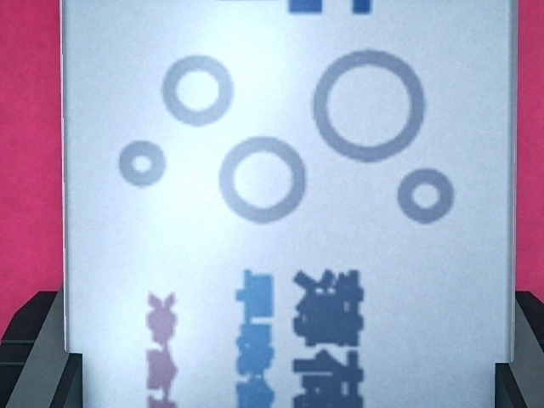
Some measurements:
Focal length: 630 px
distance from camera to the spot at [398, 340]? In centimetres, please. Depth: 8cm.
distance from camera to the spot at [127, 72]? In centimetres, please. Depth: 8cm.
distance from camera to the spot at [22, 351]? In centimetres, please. Depth: 8cm.
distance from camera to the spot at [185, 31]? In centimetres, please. Depth: 8cm.
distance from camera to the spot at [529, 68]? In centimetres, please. Depth: 12cm.
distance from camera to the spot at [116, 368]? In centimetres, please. Depth: 8cm.
